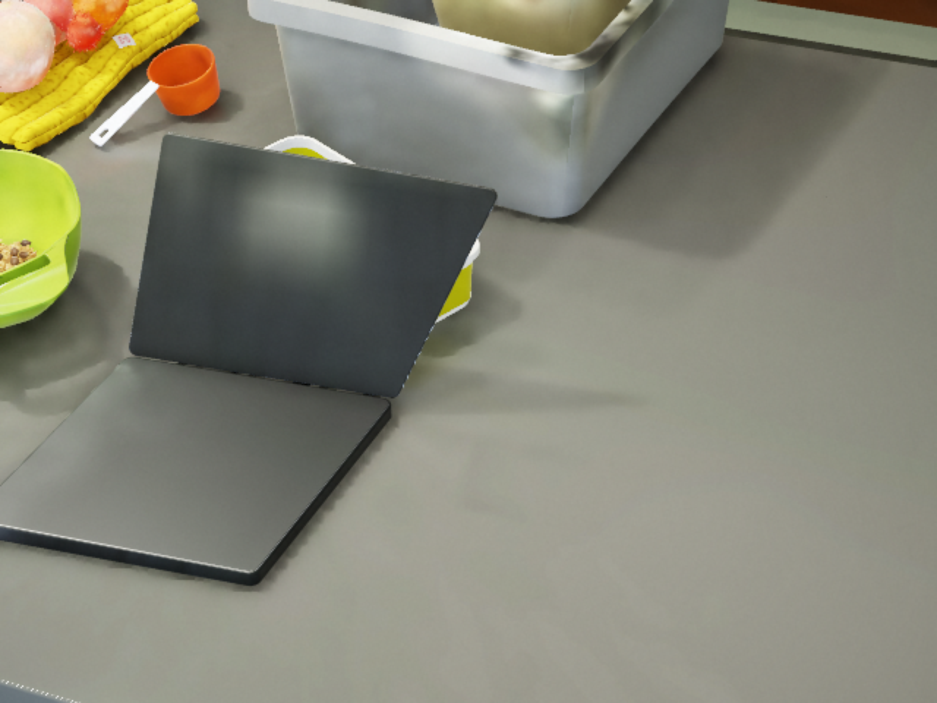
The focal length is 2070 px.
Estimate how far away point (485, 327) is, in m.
1.628
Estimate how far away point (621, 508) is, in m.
1.456
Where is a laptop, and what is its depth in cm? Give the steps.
Location: (252, 289)
Edges: (144, 566), (333, 161)
Size in the image = sqrt((333 - 144)**2 + (566 - 161)**2) = 447 px
Real size ~ 32.7 cm
Depth = focal length * real size / size in the image = 2070 * 32.7 / 447 = 151.4 cm
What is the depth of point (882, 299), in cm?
163.8
